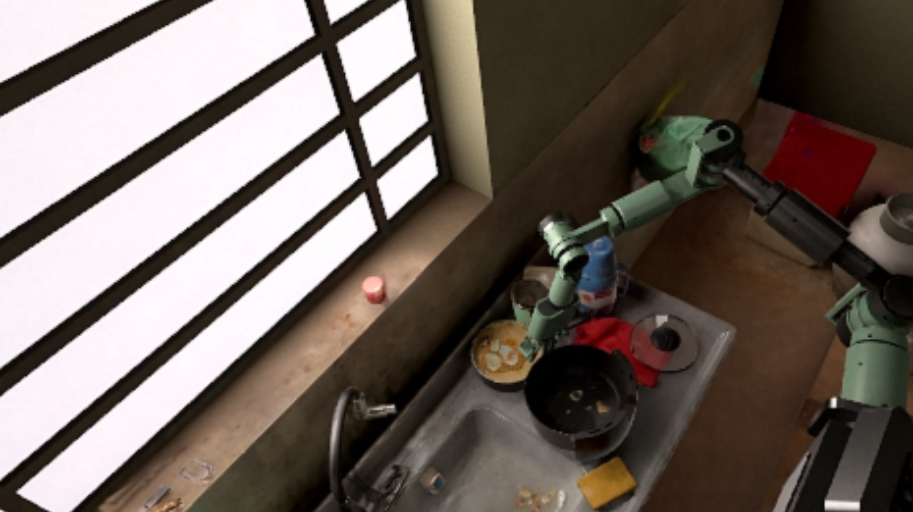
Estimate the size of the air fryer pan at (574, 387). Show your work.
Physical size ≈ 26.6 cm
Opposite edges: (581, 343), (581, 460)
Size in the image = 460 − 343 = 117 px
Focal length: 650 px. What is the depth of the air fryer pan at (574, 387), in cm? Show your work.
Distance from the camera = focal length × physical size / size in the image = 650 × 26.6 / 117 = 147.8 cm
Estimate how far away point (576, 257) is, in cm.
114.3
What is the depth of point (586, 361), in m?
1.538
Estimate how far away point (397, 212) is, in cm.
142.4
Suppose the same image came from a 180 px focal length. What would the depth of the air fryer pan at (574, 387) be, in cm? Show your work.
Distance from the camera = focal length × physical size / size in the image = 180 × 26.6 / 117 = 40.9 cm
